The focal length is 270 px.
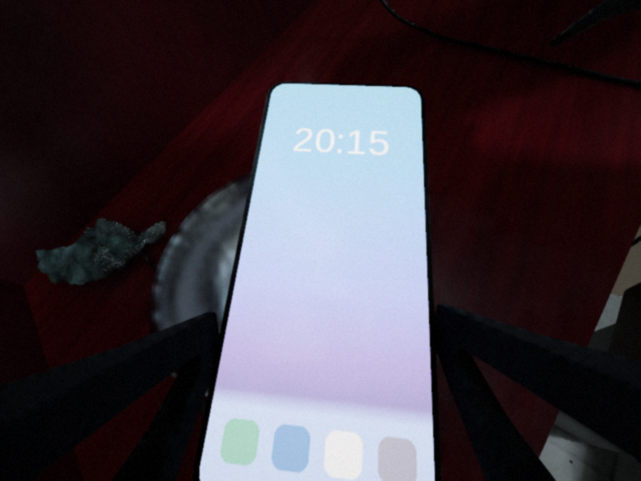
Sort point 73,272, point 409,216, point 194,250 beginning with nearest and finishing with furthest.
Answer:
point 409,216
point 194,250
point 73,272

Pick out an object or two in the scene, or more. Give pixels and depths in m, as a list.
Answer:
- black charger cable (399, 17): 0.372 m
- phone (313, 204): 0.110 m
- cloth (95, 264): 0.285 m

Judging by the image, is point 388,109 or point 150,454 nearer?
point 150,454

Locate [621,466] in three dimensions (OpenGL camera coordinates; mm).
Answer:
(510, -383, -455)

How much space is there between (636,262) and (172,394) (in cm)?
124.5

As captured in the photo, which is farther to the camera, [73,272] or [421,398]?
[73,272]

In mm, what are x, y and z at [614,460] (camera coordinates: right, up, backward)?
(516, -385, -470)

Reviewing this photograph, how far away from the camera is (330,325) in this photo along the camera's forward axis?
0.094m

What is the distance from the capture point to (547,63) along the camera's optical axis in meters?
0.283

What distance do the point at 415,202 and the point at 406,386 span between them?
0.220 ft

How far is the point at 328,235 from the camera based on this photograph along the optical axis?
0.345 ft

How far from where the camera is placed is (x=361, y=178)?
0.370ft

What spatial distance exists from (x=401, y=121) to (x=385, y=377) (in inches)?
4.15

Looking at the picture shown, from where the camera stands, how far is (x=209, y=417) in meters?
0.087

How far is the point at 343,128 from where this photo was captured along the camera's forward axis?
0.399 feet

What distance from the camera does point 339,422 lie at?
8.5cm

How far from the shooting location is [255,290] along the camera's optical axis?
10.0 cm

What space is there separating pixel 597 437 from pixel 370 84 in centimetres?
63.4
